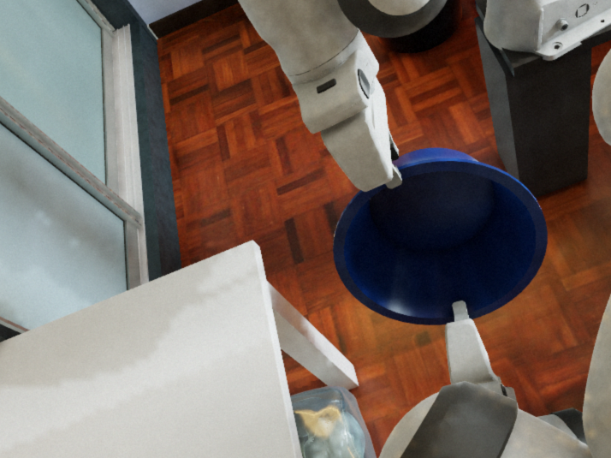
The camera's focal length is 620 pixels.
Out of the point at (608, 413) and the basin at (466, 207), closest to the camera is the point at (608, 413).
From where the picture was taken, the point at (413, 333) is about 122 cm away.
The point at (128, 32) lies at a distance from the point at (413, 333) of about 126 cm.
